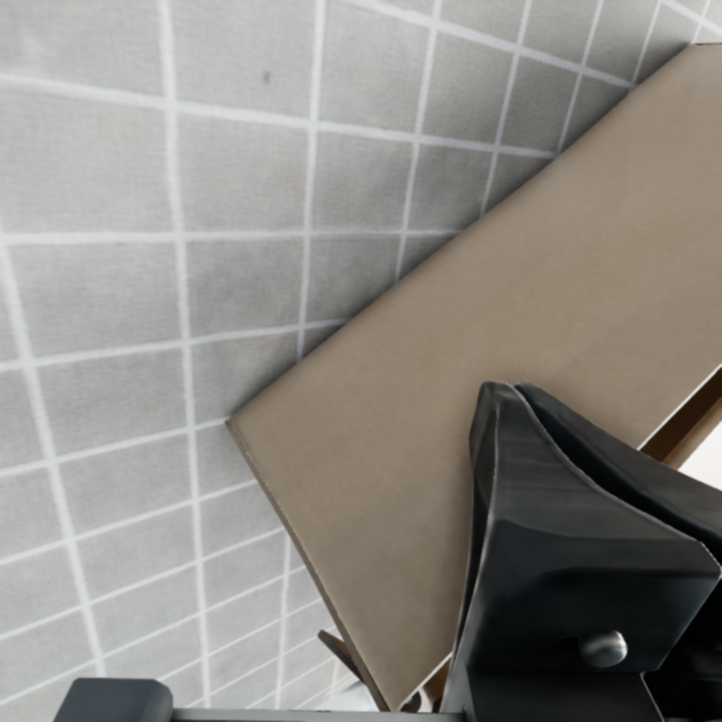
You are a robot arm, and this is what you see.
In the direction the gripper is pointing, how far off is the spot at pixel (538,327)? Tell me briefly.
Approx. 3.8cm.

Which way is the spot at pixel (685,293) from the fingertips, left or right, and how far? Tell me briefly.
Probably 6.4cm right.

The spot at pixel (538,327) left of the gripper?
Nope

Along the approach direction, how far is the spot at pixel (685,293) past the fingertips? Tell me briefly.
3.1cm.

From the jaws, how far left or right is the spot at pixel (187,458)? Tell me briefly.
Just about 11.0cm left.

How far ahead, along the approach direction, is the spot at pixel (187,458) from the gripper fingers? Tell me briefly.
About 4.8cm, forward only.

